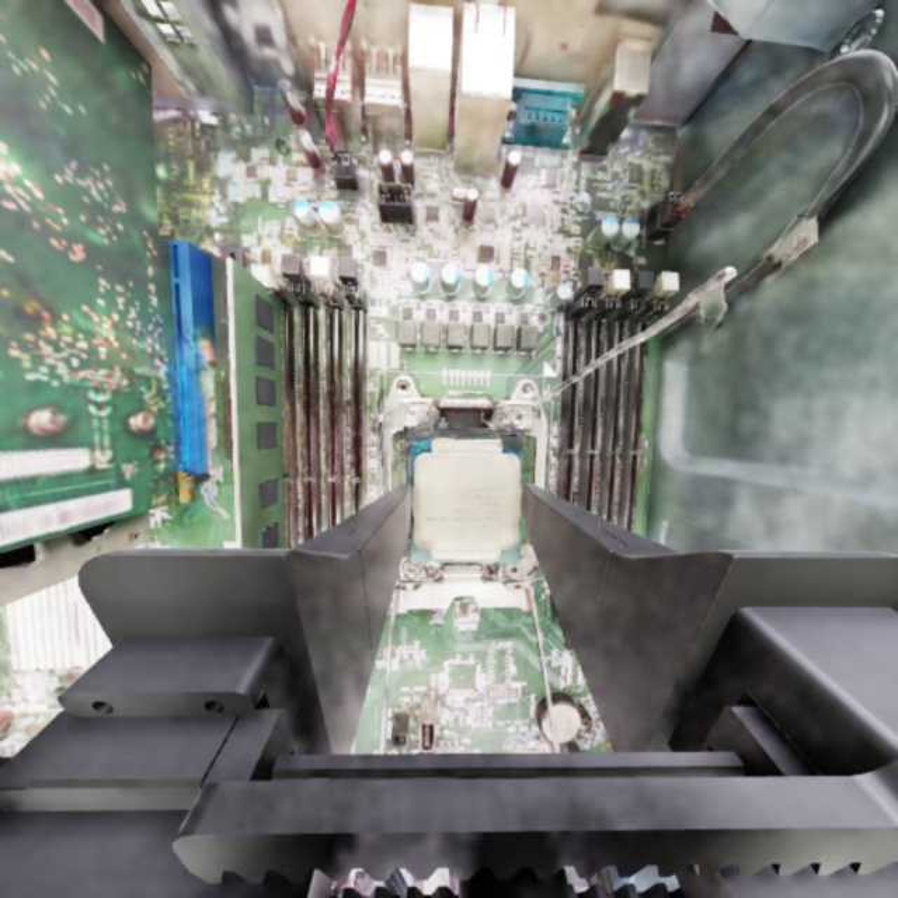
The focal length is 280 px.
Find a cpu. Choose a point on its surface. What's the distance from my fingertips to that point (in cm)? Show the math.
Where the fingertips would meet: at (464, 499), depth ≈ 11.2 cm
Cpu: at (470, 494), depth ≈ 11.0 cm
Ahead = object depth − fingertip depth = 11.0 − 11.2 = -0.2 cm
Right of the fingertips ≈ 0.3 cm
Down from the fingertips ≈ -0.1 cm
Distance = √(ahead² + right² + down²) = √((-0.2)² + 0.3² + (-0.1)²) = 0.4 cm
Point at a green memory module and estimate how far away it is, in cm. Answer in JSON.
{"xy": [261, 418], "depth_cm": 10.0}
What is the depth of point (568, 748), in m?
0.137
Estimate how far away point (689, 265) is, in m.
0.118
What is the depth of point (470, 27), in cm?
8.7
